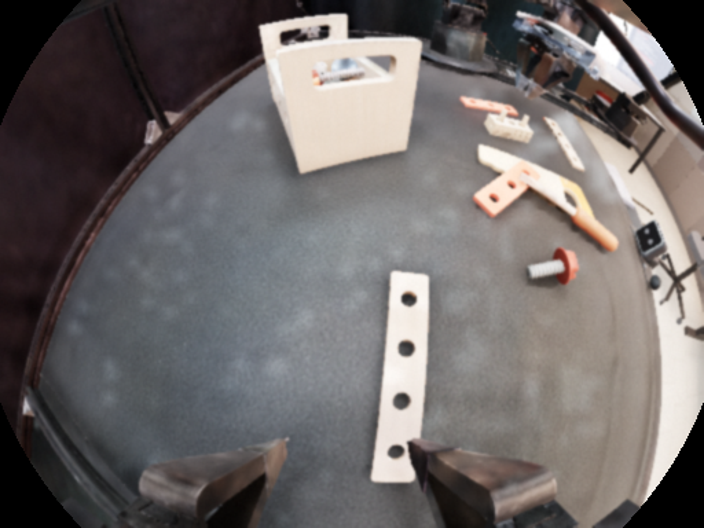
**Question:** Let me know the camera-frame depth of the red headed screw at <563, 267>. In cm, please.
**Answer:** Around 17.8 centimeters.

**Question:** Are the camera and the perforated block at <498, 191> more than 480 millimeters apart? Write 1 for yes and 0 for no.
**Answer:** 0

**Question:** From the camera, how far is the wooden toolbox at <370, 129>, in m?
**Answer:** The depth is 0.233 meters.

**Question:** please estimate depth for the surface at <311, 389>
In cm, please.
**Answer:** Close to 15.9 centimeters.

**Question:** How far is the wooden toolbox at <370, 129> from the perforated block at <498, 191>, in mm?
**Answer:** approx 145 millimeters

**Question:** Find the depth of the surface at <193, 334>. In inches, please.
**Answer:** I'd estimate 6.9 inches.

